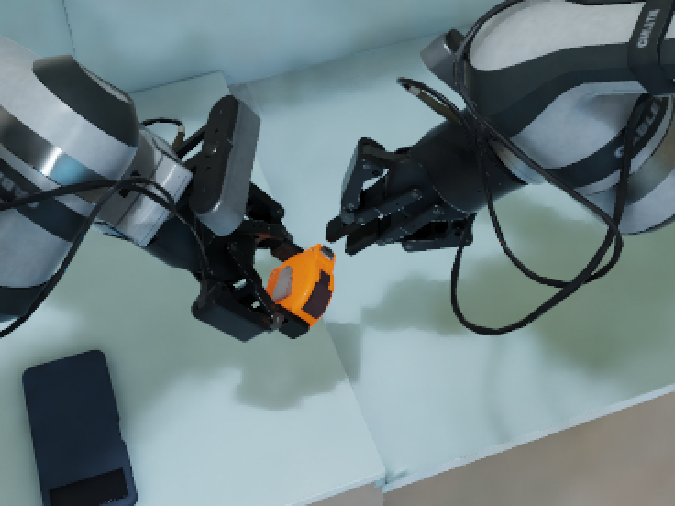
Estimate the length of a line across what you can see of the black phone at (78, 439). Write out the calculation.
Real size ≈ 7.8 cm
Opposite edges: (33, 450), (119, 430)
Apparent size = √((119 − 33)² + (450 − 430)²) = 88 px
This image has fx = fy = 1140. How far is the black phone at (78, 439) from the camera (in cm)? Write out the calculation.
Distance = focal length × real size / apparent size = 1140 × 7.8 / 88 = 101.0 cm
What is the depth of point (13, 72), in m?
0.765
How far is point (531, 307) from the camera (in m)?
1.188
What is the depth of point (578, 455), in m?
1.241
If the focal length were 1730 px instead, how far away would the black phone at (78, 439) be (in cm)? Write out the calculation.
Distance = focal length × real size / apparent size = 1730 × 7.8 / 88 = 153.3 cm
